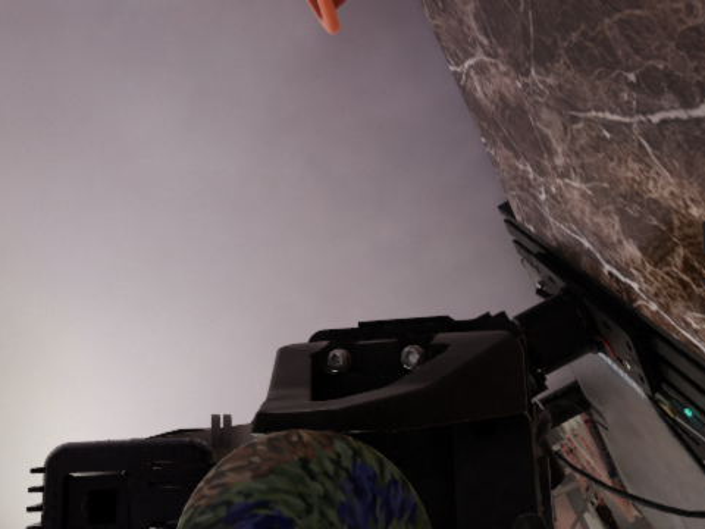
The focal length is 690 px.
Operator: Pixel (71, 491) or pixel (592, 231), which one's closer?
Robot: Pixel (71, 491).
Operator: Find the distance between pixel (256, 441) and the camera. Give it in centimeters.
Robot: 11.6 cm.
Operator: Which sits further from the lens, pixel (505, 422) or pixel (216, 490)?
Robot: Pixel (505, 422).
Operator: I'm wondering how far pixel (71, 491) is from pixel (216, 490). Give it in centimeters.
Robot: 10.8 cm.
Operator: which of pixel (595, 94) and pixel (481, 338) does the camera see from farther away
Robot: Pixel (595, 94).
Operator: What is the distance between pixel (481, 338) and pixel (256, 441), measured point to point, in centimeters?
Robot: 7.5 cm.
